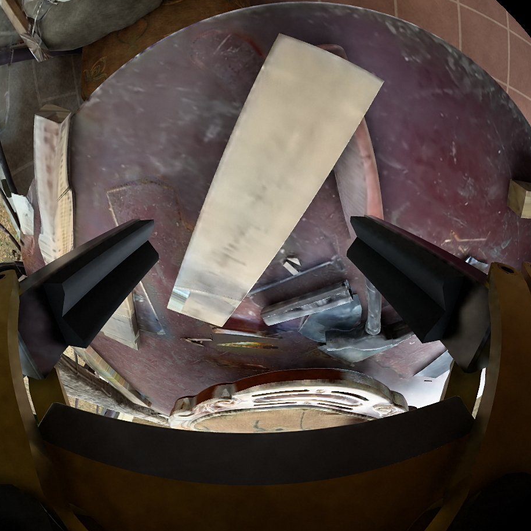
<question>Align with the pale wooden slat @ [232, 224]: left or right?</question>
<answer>left</answer>
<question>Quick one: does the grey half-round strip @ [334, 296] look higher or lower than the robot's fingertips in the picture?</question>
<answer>lower</answer>
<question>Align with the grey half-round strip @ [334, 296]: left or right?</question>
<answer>right</answer>
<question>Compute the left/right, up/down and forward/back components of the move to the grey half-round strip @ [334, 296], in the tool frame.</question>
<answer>right: 8.9 cm; down: 9.8 cm; forward: 9.6 cm</answer>
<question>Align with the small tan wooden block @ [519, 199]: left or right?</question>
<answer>right</answer>
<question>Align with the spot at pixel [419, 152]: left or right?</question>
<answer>right</answer>
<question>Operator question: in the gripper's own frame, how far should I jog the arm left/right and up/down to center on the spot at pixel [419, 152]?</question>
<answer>right: 14.5 cm; up: 5.8 cm</answer>
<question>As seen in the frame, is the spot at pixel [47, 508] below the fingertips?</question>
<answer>yes</answer>
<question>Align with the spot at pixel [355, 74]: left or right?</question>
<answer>right</answer>
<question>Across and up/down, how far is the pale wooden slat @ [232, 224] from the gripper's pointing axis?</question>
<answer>left: 1.5 cm; down: 1.3 cm</answer>
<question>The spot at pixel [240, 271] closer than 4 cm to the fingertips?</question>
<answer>no</answer>
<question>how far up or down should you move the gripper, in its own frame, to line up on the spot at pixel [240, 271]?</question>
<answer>down: 5.9 cm</answer>
